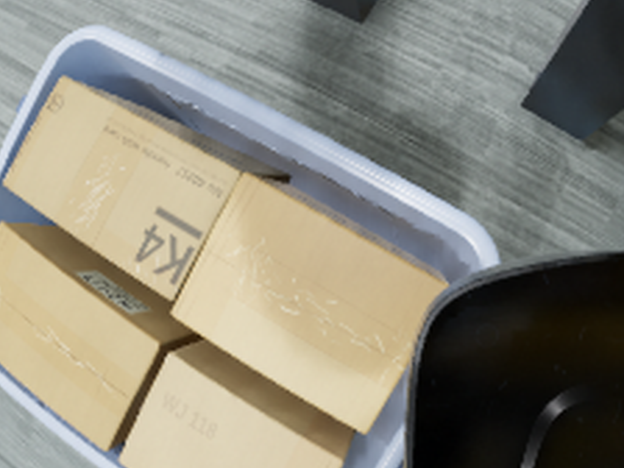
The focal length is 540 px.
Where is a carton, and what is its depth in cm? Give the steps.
Position in the image: (282, 305)
Opposite edges: (263, 375), (353, 221)
Span in the image = √((353 - 263)² + (375 - 221)²) = 178 px
Actual span ≈ 17.6 cm
Depth = focal length · actual span / span in the image = 540 · 17.6 / 178 = 53.4 cm
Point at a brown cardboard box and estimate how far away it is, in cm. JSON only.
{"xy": [168, 215], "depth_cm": 51.9}
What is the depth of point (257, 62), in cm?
104.5
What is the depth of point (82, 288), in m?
0.510
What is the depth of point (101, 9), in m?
1.060
